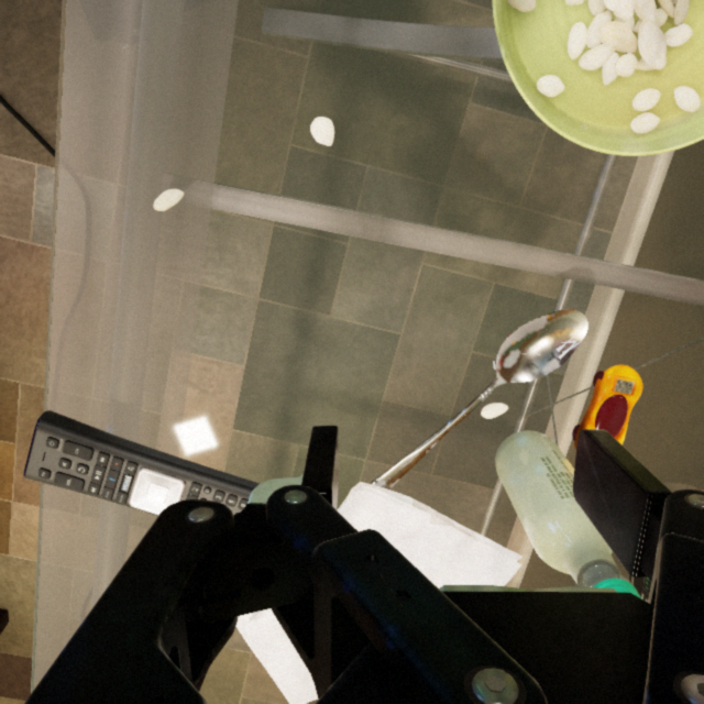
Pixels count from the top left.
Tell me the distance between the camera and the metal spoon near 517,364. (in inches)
~16.0 inches

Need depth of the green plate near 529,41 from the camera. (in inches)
~13.3 inches

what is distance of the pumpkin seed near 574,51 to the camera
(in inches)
~13.3 inches

